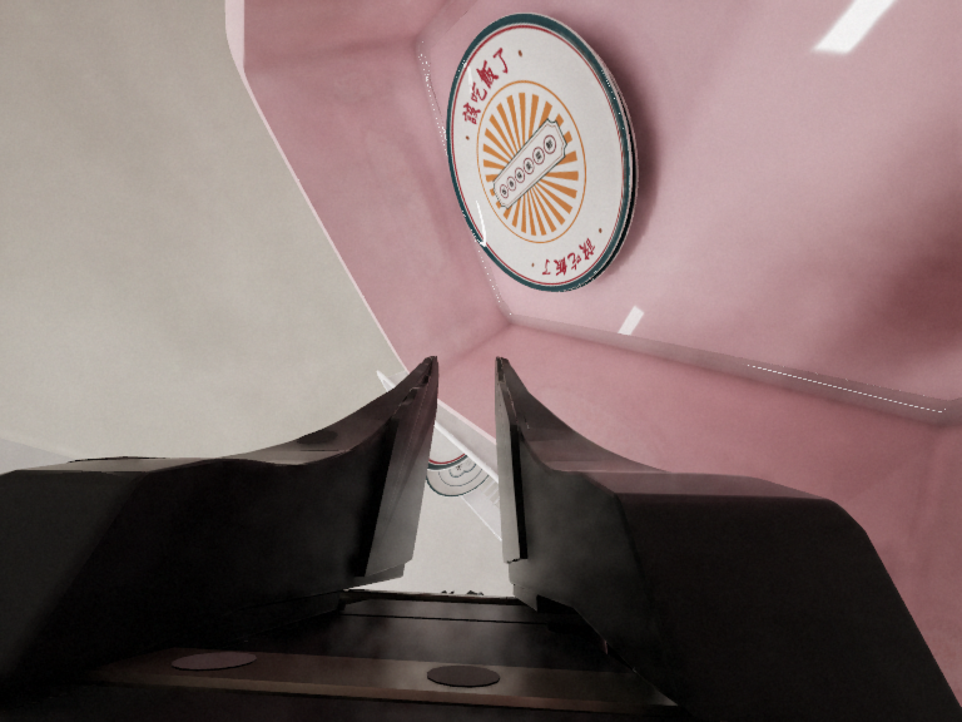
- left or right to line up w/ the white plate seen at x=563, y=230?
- Right
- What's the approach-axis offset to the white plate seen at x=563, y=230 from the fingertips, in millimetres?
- 152 millimetres
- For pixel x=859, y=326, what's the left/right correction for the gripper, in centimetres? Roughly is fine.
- 20 centimetres to the right
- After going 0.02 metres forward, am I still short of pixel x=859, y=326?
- Yes
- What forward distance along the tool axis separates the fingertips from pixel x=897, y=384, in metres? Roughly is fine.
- 0.01 metres
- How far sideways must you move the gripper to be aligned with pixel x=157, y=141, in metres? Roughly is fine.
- 0.31 metres to the left
